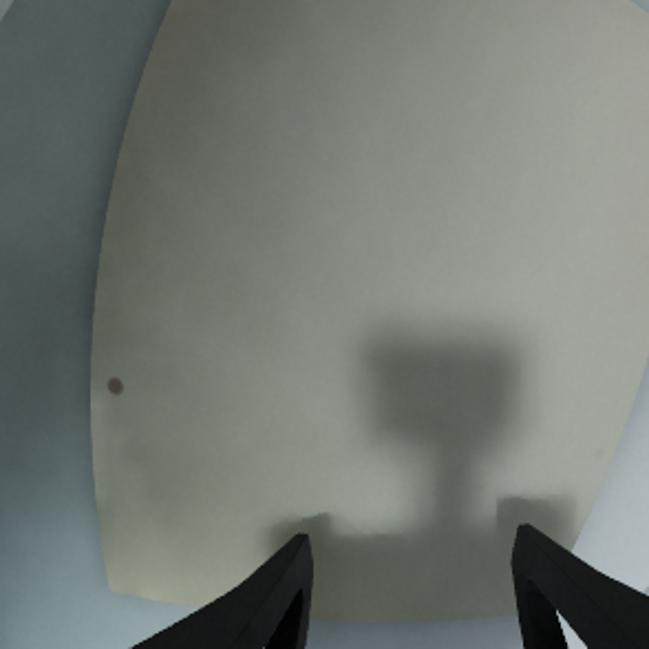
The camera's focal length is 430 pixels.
The gripper-frame move from the fingertips to the surface at <504, 458> is 31 mm right, 7 mm up and 35 mm forward.
Compared with the jaws, the surface at <594, 219> is off to the right.
The side-to-side move that centers the gripper on the surface at <197, 349> is 57 mm left.
The approach-axis offset between the TCP and the surface at <197, 349> is 19 mm.
The tool-frame vertical offset from the gripper line to the surface at <197, 349> comes out to 49 mm up.
Along where the gripper points, the separation between its tips and the surface at <594, 219> is 47 mm.
